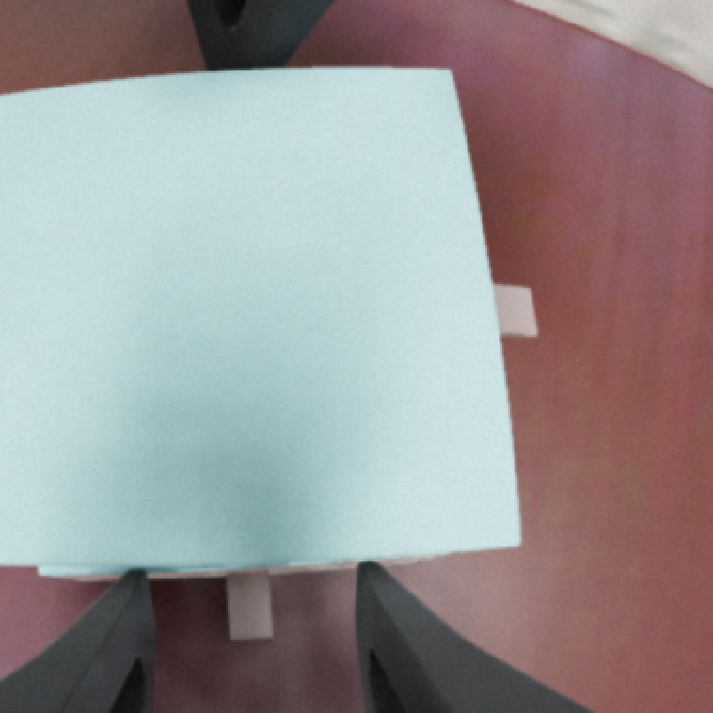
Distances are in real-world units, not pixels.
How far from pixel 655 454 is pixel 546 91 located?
0.141 m

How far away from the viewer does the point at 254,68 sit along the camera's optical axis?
0.127 meters

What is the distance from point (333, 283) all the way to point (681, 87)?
9.17 inches

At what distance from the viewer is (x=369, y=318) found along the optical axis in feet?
0.365

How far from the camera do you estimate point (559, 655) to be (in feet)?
0.566

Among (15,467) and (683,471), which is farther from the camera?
(683,471)

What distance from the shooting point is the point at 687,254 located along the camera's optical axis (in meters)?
0.226

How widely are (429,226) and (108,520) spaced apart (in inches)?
2.86

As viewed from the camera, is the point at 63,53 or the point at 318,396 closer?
the point at 318,396

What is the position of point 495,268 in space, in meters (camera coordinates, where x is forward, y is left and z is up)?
(0.212, -0.044, 0.028)

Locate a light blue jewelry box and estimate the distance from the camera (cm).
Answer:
(303, 411), 10.6 cm

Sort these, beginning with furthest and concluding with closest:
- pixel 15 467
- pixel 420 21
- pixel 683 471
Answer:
pixel 420 21, pixel 683 471, pixel 15 467

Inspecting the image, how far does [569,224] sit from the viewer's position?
0.223 meters

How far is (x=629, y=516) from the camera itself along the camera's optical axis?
18.9 centimetres

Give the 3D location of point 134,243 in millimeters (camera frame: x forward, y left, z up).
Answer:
(111, 38, 20)

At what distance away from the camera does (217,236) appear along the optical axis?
11.3cm

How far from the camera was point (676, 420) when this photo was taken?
0.665 ft

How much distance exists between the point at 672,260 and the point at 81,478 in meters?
0.207
